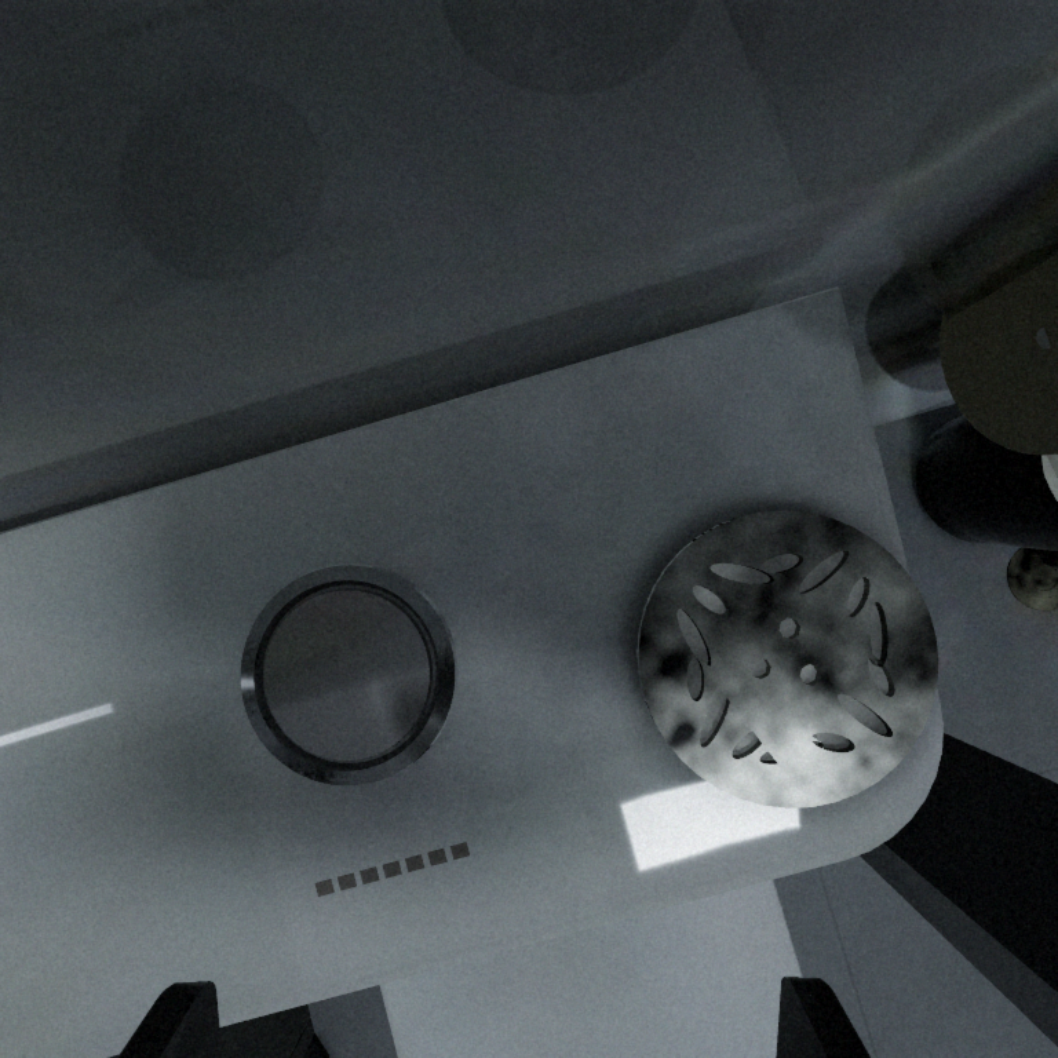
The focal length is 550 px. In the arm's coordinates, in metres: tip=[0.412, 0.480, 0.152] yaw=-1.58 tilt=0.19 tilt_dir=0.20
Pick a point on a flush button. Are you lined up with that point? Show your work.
Flush button: pixel (375, 681)
Where the gripper would land: (522, 796)
Offset right in the picture ≈ -0.043 m
Offset up in the picture ≈ 0.035 m
Picture right, in the arm's axes = (cos(yaw), sin(yaw)) = (cos(-1.58), sin(-1.58)) = (-0.009, -1.000)
Picture up, in the arm's axes = (-sin(yaw), cos(yaw)) = (1.000, -0.009)
Move = offset right × picture right + offset up × picture up = -0.043 × (-0.009, -1.000) + 0.035 × (1.000, -0.009) = (0.035, 0.043) m
Goal = tip + move = (0.412, 0.480) + (0.035, 0.043) = (0.447, 0.523) m
Distance to move = √(0.035² + 0.043²) = 0.055 m
Lined up (within 0.02 m)? 0.055 ≥ 0.02, so no
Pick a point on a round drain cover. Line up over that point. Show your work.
Round drain cover: pixel (754, 626)
Where the gripper would land: (522, 796)
Offset right in the picture ≈ 0.066 m
Offset up in the picture ≈ 0.052 m
Picture right, in the arm's axes = (cos(yaw), sin(yaw)) = (cos(-1.58), sin(-1.58)) = (-0.009, -1.000)
Picture up, in the arm's axes = (-sin(yaw), cos(yaw)) = (1.000, -0.009)
Move = offset right × picture right + offset up × picture up = 0.066 × (-0.009, -1.000) + 0.052 × (1.000, -0.009) = (0.051, -0.066) m
Goal = tip + move = (0.412, 0.480) + (0.051, -0.066) = (0.463, 0.414) m
Distance to move = √(0.051² + (-0.066)²) = 0.083 m
Lined up to begin with (within 0.02 m)? 0.083 ≥ 0.02, so no
